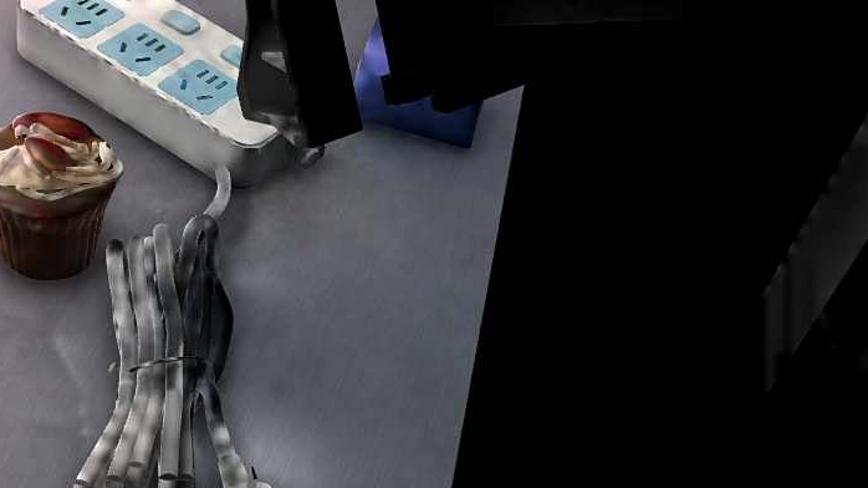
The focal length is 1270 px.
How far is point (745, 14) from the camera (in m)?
0.305
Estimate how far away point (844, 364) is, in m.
1.040
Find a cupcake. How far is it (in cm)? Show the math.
Location: (35, 178)
Edges: (12, 269), (64, 116)
Size in the image = √((64 − 12)² + (269 − 116)²) = 162 px
Physical size ≈ 7.6 cm
Distance = focal length × physical size / size in the image = 1270 × 7.6 / 162 = 59.6 cm
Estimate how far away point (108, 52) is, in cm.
66.7
